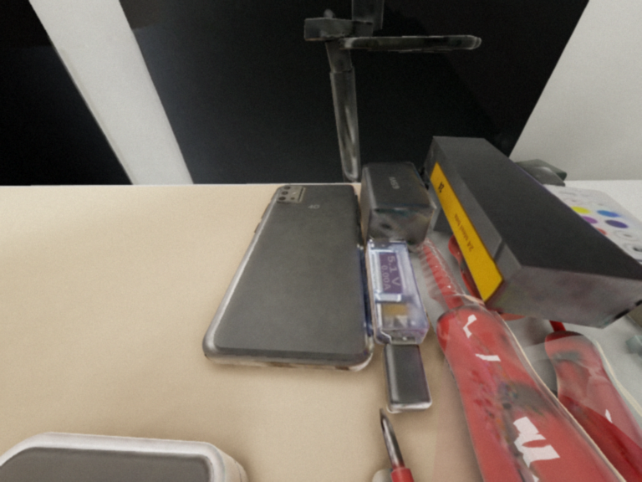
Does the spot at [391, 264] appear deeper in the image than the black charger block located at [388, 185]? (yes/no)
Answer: No.
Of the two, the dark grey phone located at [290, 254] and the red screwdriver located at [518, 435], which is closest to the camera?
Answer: Of the dark grey phone located at [290, 254] and the red screwdriver located at [518, 435], the one in front from the camera's view is the red screwdriver.
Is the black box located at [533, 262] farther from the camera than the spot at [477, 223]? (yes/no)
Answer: No.
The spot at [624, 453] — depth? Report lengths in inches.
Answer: Judging by eye, the spot at [624, 453] is 2.5 inches from the camera.
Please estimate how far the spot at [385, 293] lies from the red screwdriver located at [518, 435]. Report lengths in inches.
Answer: In the real scene, the spot at [385, 293] and the red screwdriver located at [518, 435] are separated by 2.4 inches, point to point.
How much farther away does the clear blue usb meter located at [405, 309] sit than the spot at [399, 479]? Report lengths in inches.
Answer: In this image, the clear blue usb meter located at [405, 309] is behind the spot at [399, 479] by roughly 1.6 inches.
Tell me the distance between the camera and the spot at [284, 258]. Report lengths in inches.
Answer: The spot at [284, 258] is at a depth of 5.4 inches.
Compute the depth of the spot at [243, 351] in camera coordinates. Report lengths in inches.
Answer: From where the picture was taken, the spot at [243, 351] is about 3.8 inches away.
